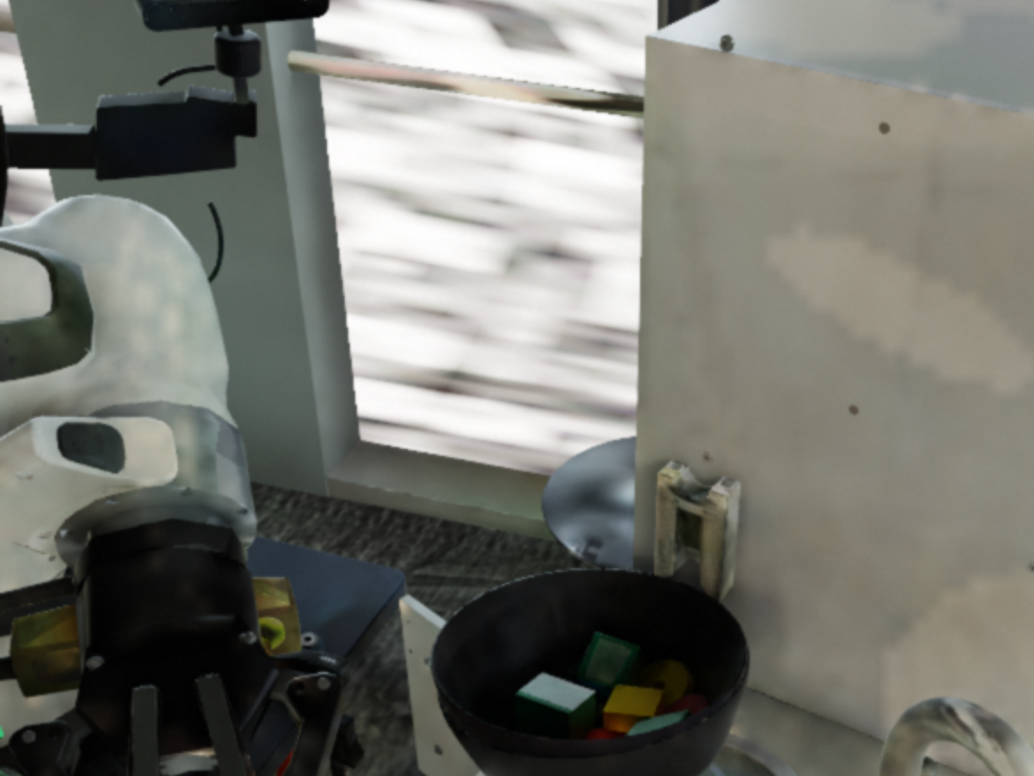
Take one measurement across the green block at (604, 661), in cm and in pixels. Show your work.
Actual size ≈ 3.4 cm
Opposite edges: (585, 649), (634, 680)
Size in the image = √((634 − 585)² + (680 − 649)²) = 58 px
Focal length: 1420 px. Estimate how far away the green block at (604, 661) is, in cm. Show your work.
Distance from the camera = focal length × actual size / size in the image = 1420 × 3.4 / 58 = 83.2 cm
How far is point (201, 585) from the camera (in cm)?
60.8
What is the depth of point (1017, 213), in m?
0.637
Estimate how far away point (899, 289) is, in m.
0.686
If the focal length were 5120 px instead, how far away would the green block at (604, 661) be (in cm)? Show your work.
Distance from the camera = focal length × actual size / size in the image = 5120 × 3.4 / 58 = 300.1 cm
